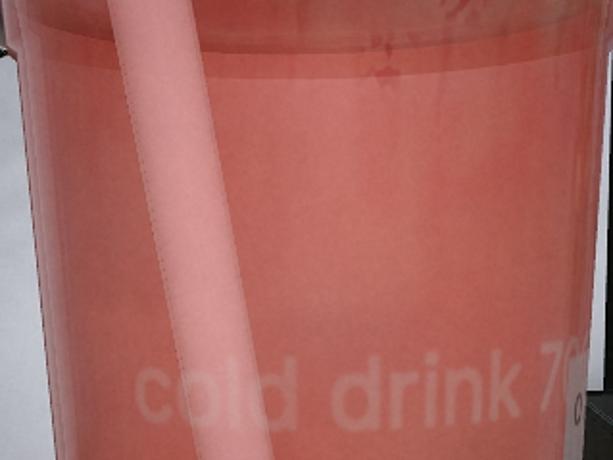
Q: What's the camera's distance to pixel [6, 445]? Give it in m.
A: 0.693m
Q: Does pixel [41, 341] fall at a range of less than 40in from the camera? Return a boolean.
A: True
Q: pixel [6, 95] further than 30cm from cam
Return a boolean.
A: True
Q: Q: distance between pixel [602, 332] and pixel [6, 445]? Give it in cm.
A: 42.8cm
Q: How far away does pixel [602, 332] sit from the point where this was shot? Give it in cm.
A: 72.2cm
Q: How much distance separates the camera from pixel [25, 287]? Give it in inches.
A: 27.0in
